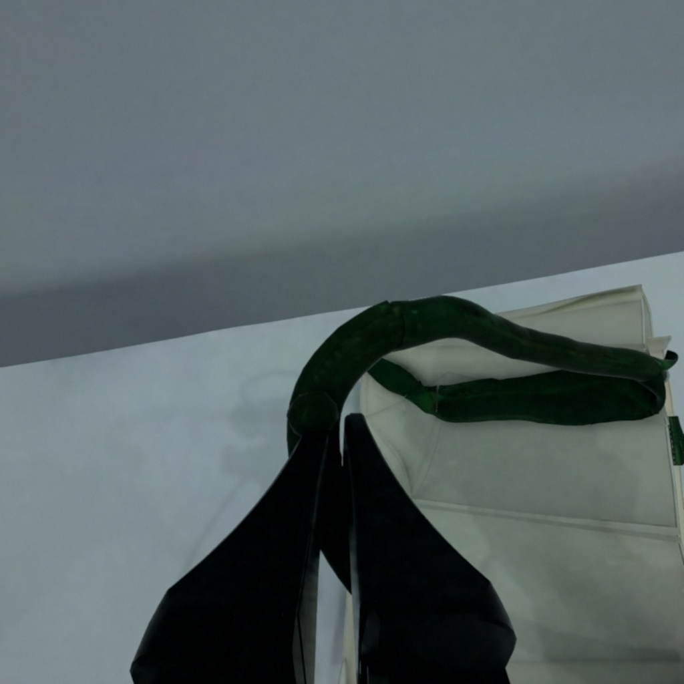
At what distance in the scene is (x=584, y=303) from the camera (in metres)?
0.225

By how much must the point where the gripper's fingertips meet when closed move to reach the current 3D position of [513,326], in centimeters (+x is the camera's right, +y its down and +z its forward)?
(6.6, -3.9, 0.7)

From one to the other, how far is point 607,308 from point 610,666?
7.39 inches

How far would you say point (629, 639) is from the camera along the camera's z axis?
164mm

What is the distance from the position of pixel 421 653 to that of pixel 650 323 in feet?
0.894

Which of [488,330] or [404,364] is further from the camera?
[404,364]

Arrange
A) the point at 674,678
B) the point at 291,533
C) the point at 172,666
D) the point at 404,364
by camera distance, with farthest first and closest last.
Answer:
the point at 404,364 → the point at 674,678 → the point at 291,533 → the point at 172,666

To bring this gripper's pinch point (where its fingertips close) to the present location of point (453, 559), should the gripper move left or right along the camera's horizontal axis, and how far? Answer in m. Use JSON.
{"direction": "right", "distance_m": 0.022}

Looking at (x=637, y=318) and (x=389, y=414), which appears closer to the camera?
(x=637, y=318)

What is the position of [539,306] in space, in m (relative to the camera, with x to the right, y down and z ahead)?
(0.143, -0.026, 0.248)

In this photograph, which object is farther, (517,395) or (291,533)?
(517,395)

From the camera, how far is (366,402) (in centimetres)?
35.5

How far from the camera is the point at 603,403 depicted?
0.192m

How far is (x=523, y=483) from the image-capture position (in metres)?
0.208

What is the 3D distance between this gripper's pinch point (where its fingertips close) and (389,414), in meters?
0.221

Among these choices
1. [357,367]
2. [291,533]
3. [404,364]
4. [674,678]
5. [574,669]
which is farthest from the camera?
[404,364]

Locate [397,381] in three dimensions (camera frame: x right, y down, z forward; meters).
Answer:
(0.051, 0.037, 0.320)

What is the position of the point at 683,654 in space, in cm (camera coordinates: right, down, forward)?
(14.9, 13.6, 15.0)

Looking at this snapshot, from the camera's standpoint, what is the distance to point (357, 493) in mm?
81

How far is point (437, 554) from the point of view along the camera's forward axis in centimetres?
6.3

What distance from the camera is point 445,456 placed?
25.8cm

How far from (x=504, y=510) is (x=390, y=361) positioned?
0.159m

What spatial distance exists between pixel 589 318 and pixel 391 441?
18.5 centimetres

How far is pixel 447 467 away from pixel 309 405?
0.188 metres

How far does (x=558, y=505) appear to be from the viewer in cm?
19.0

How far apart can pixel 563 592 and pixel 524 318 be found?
0.538 ft

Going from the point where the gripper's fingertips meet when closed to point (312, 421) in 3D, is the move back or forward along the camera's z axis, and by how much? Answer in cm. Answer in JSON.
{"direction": "back", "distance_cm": 1.8}
